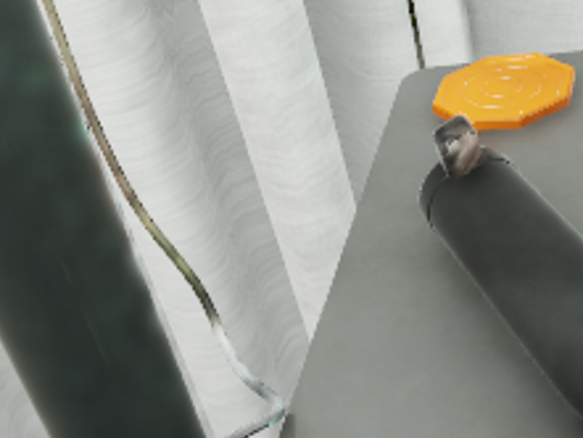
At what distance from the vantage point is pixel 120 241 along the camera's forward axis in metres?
0.15

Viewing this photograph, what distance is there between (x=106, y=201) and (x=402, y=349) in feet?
0.80

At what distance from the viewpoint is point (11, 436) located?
39.96 inches

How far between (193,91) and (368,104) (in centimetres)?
16.2

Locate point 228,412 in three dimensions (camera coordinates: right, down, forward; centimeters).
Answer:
(-6.3, 19.0, 93.1)

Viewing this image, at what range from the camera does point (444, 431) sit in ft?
1.10

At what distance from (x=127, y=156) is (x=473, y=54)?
343mm

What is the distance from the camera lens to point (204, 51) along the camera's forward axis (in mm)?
860

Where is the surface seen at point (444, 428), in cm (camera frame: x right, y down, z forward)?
(5.1, 7.2, 33.8)

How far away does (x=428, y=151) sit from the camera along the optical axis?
481mm

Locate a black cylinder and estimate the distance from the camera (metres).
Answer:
[513,233], 0.353 metres

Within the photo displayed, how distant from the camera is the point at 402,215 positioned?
44.4 centimetres

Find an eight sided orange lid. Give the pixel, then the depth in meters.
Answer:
(507, 85), 0.503 meters

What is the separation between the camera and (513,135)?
0.47 meters

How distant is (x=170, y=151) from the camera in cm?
77.0
